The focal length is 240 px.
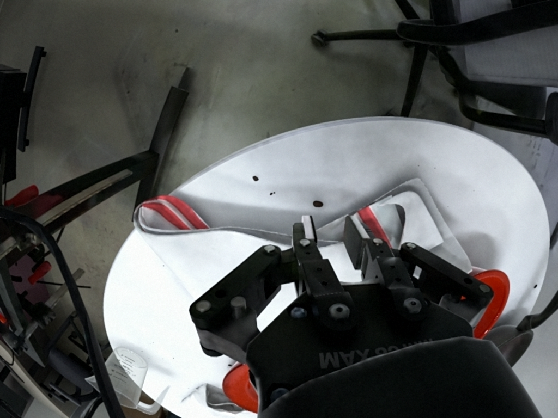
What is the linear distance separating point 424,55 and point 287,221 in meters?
0.85

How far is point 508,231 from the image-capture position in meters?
0.22

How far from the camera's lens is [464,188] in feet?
0.66

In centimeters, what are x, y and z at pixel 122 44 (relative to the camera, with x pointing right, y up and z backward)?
(-67.3, 71.0, -72.2)

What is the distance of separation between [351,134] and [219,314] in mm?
166

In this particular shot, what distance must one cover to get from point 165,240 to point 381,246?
0.15 meters

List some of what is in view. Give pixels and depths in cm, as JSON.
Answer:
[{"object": "clear measuring cup", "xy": [131, 376], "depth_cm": 26.3}]

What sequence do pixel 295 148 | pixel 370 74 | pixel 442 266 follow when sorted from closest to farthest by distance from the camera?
1. pixel 442 266
2. pixel 295 148
3. pixel 370 74

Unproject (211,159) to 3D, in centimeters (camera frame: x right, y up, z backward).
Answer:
(-27.0, 19.6, -92.7)

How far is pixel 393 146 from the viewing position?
189 mm

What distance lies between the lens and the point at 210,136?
89.2 cm

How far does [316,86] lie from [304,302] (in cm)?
89.6

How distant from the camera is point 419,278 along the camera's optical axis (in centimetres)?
11.2

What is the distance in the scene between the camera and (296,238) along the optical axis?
14.1cm

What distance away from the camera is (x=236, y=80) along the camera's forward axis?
2.667ft

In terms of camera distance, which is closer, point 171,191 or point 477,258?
point 477,258

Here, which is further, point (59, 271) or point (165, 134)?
point (59, 271)

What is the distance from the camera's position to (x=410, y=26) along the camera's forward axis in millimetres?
323
